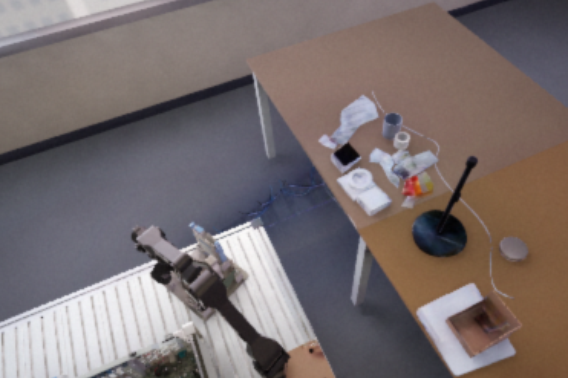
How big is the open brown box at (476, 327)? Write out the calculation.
Physical size: about 18.2 cm
Endpoints: (457, 340), (508, 308)
Size in the image = sqrt((508 - 457)^2 + (340 - 308)^2) = 60 px
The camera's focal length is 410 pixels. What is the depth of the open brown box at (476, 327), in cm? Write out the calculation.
Depth = focal length * physical size / size in the image = 410 * 18.2 / 60 = 124.4 cm
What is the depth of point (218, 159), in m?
2.821
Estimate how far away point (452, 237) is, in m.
1.535
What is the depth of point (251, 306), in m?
1.349
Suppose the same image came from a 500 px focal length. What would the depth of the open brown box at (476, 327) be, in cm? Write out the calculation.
Depth = focal length * physical size / size in the image = 500 * 18.2 / 60 = 151.7 cm
